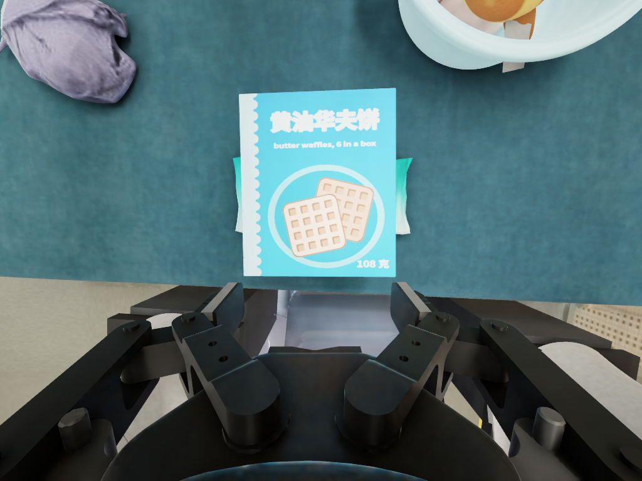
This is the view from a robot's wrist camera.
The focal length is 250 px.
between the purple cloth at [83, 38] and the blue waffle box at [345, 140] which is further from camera the purple cloth
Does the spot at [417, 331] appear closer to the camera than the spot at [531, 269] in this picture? yes
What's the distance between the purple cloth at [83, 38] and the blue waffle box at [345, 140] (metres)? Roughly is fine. 0.31 m
